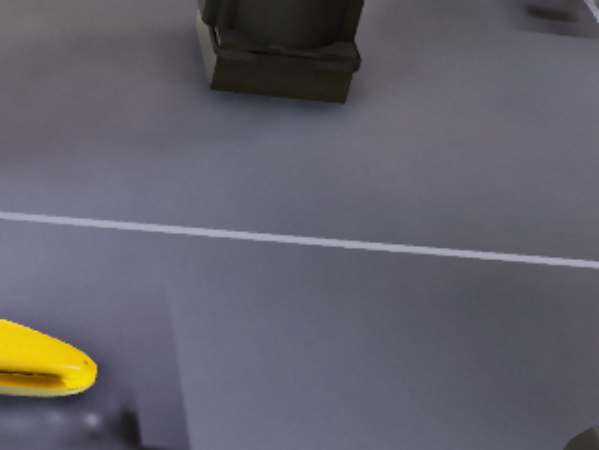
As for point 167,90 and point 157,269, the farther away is point 167,90.
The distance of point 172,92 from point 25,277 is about 155 millimeters.
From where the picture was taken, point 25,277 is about 590 millimeters away.
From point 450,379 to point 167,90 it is 200 millimeters.
